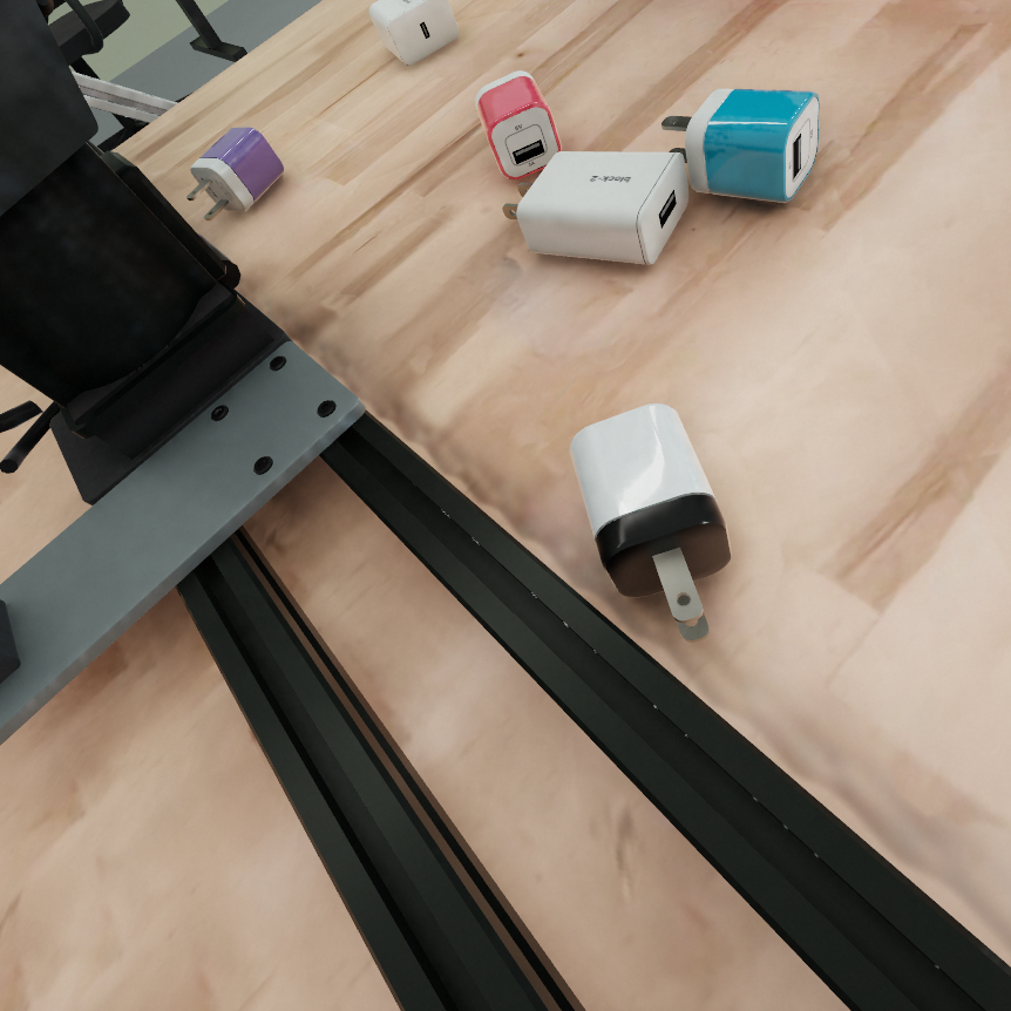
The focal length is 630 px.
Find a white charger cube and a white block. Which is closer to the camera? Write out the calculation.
White charger cube: at (635, 488), depth ~ 14.1 cm
White block: at (432, 21), depth ~ 38.0 cm
Comparison: 14.1 < 38.0
Closer to the camera: white charger cube
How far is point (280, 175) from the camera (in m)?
0.360
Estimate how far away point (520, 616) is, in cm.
14.7
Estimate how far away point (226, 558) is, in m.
0.181
